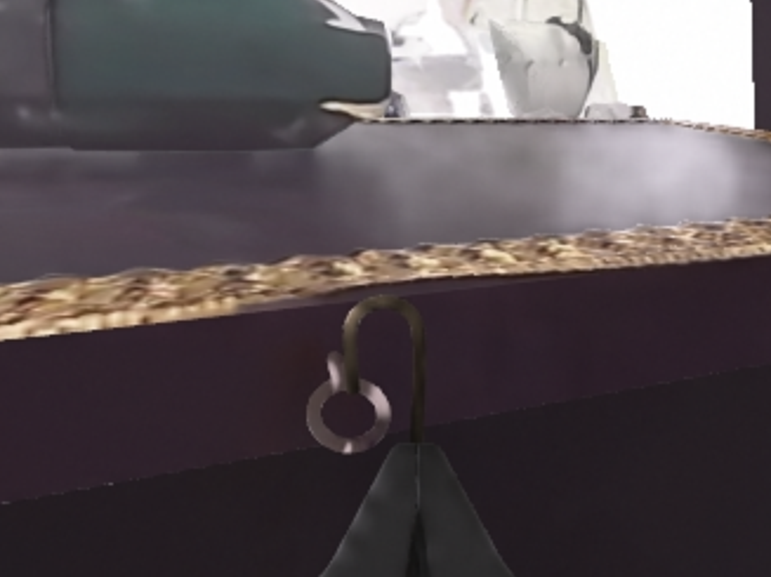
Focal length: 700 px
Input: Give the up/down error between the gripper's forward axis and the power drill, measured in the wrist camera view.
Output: In the gripper's frame, the power drill sits relative to its pointing line, up or down, at 0.033 m up.
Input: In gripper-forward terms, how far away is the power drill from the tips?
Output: Moving straight along its axis, the tool tip reaches the level of the power drill after 0.169 m.
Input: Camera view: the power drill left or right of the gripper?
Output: To line up with the power drill, the gripper must shift left.
